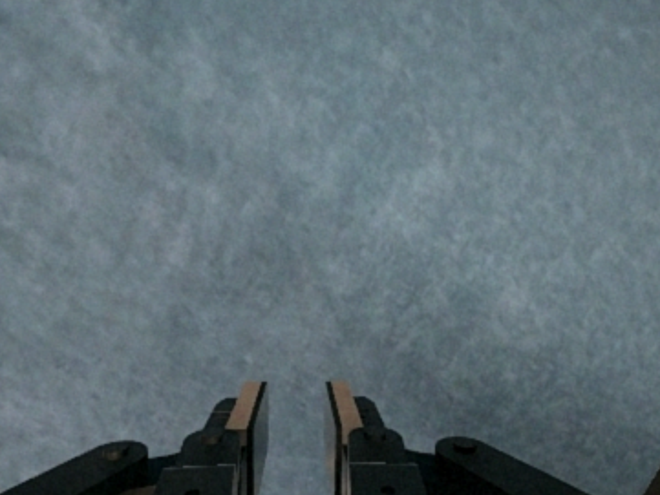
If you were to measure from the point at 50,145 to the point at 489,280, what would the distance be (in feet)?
1.104

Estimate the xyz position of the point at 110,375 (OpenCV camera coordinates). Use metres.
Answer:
(-0.165, 0.096, 0.374)

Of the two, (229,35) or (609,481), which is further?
(609,481)

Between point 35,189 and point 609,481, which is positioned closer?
point 35,189

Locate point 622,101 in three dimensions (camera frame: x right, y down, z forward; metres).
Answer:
(0.219, -0.109, 0.381)

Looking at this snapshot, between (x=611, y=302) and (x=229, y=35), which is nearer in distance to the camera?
(x=229, y=35)

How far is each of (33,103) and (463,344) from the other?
36.0 cm

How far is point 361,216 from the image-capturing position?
376mm

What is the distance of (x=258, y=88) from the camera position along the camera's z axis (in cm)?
36.7

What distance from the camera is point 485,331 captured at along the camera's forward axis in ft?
1.268

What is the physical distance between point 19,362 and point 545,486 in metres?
0.392

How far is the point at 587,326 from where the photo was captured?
1.281ft

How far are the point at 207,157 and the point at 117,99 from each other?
74mm

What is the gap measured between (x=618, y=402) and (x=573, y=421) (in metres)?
0.039

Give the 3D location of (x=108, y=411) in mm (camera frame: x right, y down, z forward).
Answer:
(-167, 125, 375)

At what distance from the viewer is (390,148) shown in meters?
0.375

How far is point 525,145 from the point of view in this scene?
1.245 feet

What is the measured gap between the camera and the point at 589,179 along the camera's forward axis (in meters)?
0.384

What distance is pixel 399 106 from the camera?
373 mm

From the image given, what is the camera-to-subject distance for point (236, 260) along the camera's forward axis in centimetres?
37.4

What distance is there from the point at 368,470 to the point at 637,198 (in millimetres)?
386
